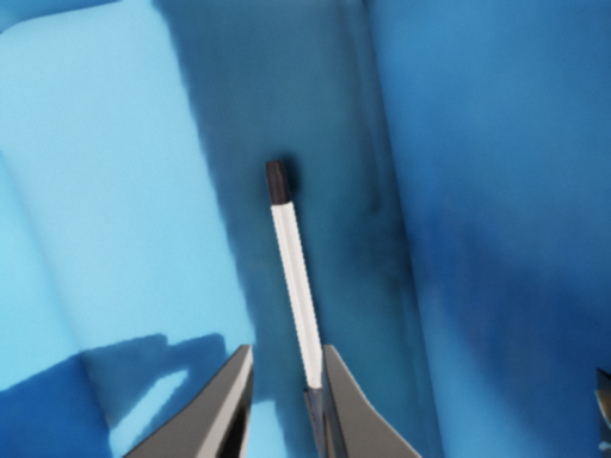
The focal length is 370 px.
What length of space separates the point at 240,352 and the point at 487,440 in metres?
0.09

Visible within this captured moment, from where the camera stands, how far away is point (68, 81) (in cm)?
12.9

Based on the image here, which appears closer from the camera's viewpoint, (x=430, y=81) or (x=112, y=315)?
(x=430, y=81)

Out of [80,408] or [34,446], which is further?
[80,408]

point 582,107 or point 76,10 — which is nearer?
point 582,107

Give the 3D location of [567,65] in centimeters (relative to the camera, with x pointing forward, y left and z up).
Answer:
(6.5, -4.6, 2.9)

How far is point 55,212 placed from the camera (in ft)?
0.45

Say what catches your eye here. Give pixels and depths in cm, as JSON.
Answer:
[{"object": "pen", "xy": [298, 272], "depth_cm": 14.1}]

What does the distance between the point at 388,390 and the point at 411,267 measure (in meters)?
0.06

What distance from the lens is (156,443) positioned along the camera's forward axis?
0.06m

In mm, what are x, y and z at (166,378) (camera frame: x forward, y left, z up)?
(154, 58, -62)

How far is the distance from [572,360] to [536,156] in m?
0.05

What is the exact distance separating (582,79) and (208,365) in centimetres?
15.1

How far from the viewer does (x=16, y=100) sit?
129mm

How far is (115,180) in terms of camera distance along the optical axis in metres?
0.14

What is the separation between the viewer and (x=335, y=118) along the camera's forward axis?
140mm

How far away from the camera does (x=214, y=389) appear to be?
8.1 cm

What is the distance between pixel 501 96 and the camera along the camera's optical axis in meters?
0.08
